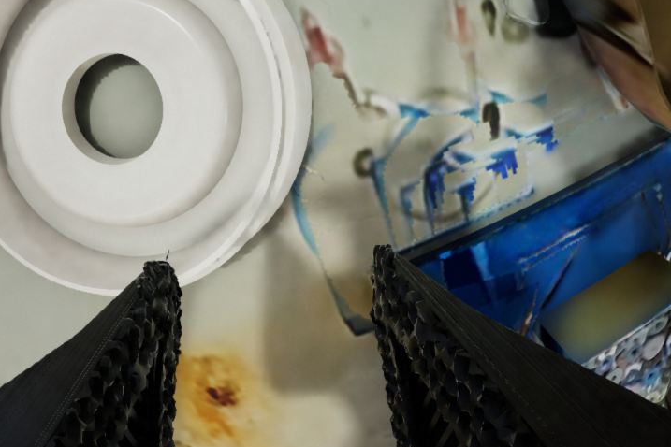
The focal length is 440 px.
**What's the horizontal offset of the white thermos cap at (23, 118) from the tool tip in this view? No need to be exact. Tell me briefly.**
Roughly 10 cm left.

**How far do I shift left or right to line up with the spot at (622, 163)? No need to be exact. Tell me briefly.**
18 cm right, roughly.

**i need the depth for the white thermos cap at (23, 118)
No need to be exact. Tell me briefly.**
About 17 cm.

**Give the distance from the end effector fingertips to the spot at (131, 188). No need to be exact. Tell me briefly.**
10 cm away.

**Report the depth value at the spot at (622, 163). No need to be exact. Tell me briefly.**
About 18 cm.

